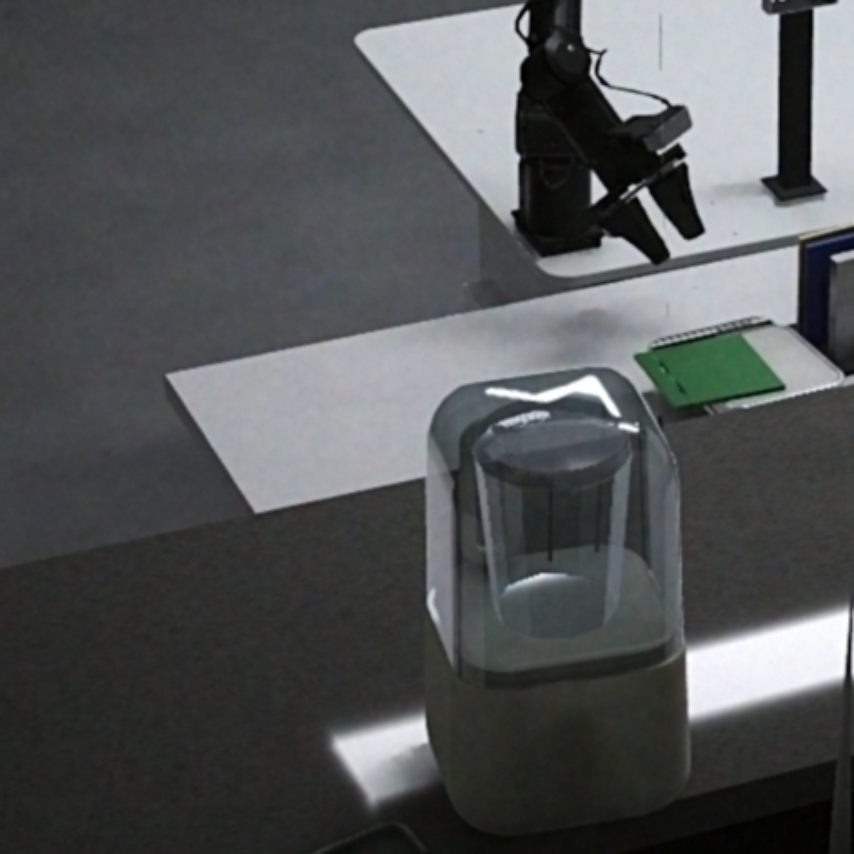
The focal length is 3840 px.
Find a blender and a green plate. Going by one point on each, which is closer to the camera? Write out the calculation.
Blender: pixel (542, 598), depth ~ 299.7 cm
Green plate: pixel (727, 360), depth ~ 393.6 cm
Comparison: 299.7 < 393.6
Closer: blender
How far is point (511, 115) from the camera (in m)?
4.585
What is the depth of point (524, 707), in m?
3.030
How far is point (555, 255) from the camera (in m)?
4.253
